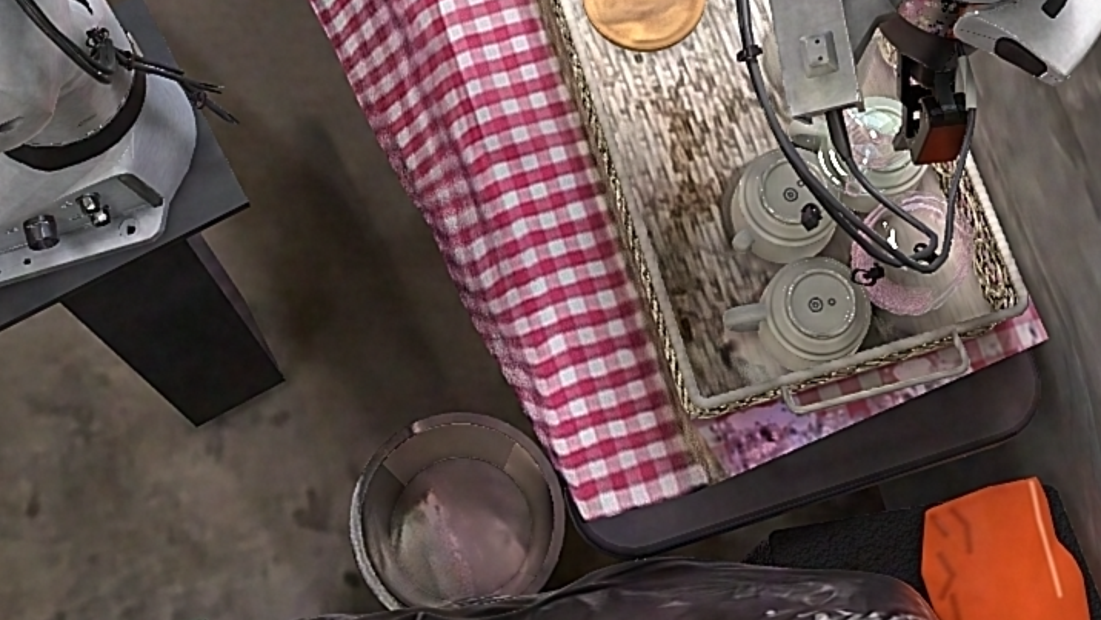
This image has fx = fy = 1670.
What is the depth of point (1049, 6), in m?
0.895
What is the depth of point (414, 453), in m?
1.710
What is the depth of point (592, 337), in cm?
124.2
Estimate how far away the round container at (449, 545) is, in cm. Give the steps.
Physical span ≈ 21.2 cm
Edges: (349, 522), (562, 493)
Span in pixels = √((562 - 349)² + (522 - 493)²) = 215 px
Distance = focal length · physical span / span in pixels = 1670 · 21.2 / 215 = 164.7 cm
